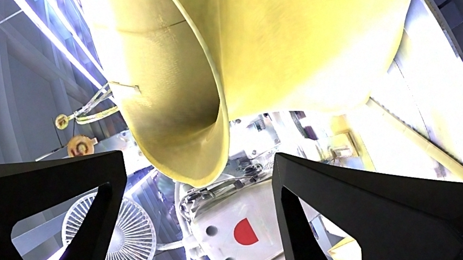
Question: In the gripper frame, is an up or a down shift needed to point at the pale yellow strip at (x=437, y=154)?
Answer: Down

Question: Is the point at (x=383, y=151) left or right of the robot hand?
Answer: Right

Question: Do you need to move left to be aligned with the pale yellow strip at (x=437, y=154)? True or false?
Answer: False

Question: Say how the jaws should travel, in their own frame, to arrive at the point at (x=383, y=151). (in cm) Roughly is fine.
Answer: 23 cm right, 10 cm down, 17 cm forward

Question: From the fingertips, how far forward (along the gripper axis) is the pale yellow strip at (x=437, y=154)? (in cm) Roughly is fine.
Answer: 9 cm

